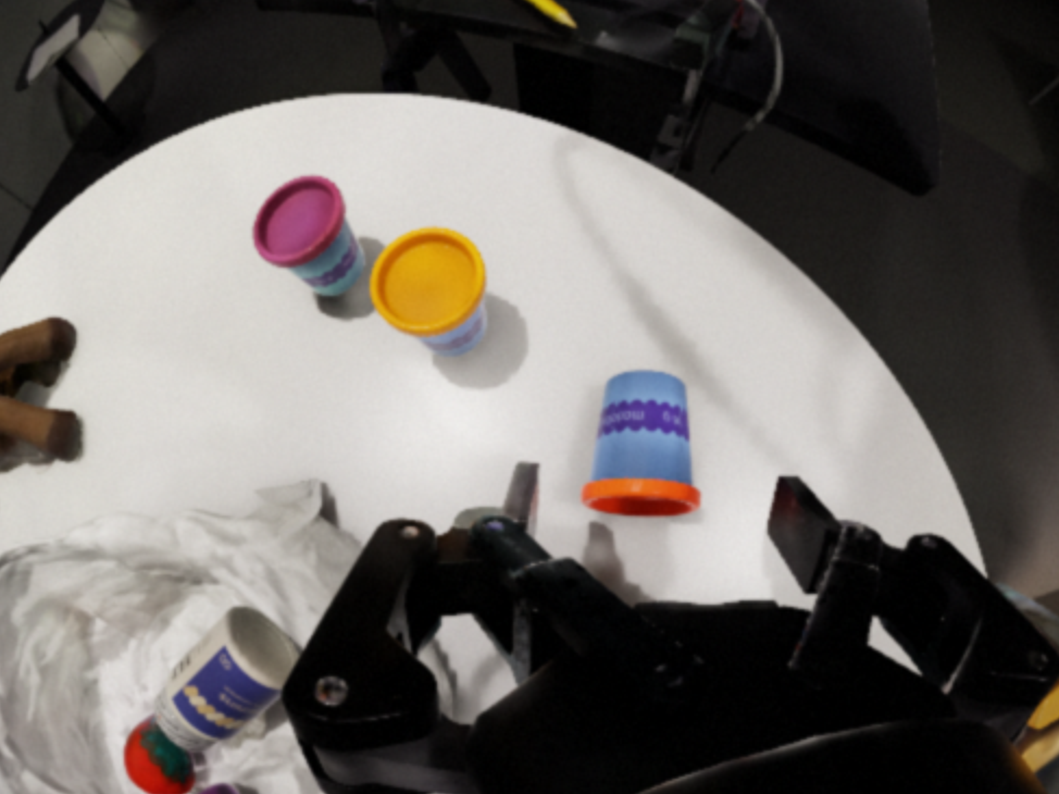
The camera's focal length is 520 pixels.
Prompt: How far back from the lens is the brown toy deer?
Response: 21.2 centimeters

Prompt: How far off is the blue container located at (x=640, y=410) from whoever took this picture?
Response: 21.1 centimeters

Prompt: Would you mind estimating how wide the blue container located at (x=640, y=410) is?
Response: 3.9 centimeters

